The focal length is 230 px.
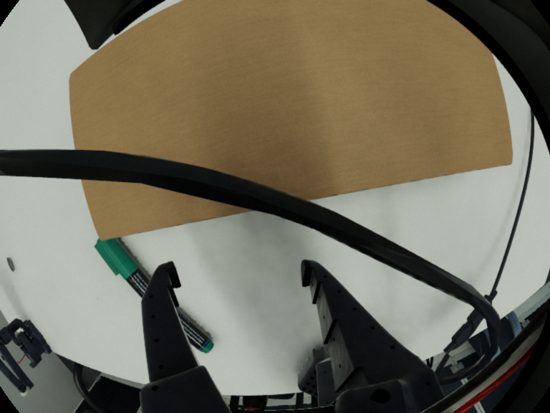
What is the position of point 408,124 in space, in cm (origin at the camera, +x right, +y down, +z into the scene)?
(5.7, -3.5, 8.1)

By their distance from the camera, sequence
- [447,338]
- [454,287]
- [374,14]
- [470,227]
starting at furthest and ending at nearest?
[447,338]
[470,227]
[374,14]
[454,287]

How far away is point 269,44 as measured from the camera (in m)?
0.078

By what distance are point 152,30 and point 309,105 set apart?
0.295 feet

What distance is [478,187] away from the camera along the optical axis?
0.414ft

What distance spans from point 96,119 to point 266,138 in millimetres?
97

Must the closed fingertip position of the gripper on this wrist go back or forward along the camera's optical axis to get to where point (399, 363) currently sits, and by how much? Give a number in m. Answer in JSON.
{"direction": "back", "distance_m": 0.058}

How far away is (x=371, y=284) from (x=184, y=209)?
13.8cm

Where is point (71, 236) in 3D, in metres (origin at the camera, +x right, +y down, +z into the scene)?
(-0.211, 0.032, 0.167)

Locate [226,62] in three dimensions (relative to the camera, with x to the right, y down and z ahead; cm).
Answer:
(-2.0, -6.1, 8.1)

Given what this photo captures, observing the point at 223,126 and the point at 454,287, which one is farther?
the point at 223,126

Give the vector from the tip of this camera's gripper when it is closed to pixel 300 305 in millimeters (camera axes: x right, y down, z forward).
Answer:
(20, 49, 58)

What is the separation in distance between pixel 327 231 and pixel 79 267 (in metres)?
0.268

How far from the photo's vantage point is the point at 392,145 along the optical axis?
8.4cm

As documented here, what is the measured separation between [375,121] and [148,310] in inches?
4.40

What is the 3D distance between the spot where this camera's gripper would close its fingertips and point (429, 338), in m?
0.204

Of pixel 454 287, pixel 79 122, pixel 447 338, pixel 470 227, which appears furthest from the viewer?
pixel 447 338

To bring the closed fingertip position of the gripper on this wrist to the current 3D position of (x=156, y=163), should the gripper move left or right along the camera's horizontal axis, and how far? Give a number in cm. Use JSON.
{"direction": "left", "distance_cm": 2.0}

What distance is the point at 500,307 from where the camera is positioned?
0.155 metres

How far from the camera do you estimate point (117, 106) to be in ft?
0.289

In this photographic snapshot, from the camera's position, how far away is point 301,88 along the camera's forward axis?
0.082 m

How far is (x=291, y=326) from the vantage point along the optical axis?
168 mm

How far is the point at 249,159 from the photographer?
9.1cm

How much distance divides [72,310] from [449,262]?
445 mm

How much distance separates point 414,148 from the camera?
0.083 meters

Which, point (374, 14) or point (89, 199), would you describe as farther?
point (89, 199)

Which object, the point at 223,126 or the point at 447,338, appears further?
the point at 447,338
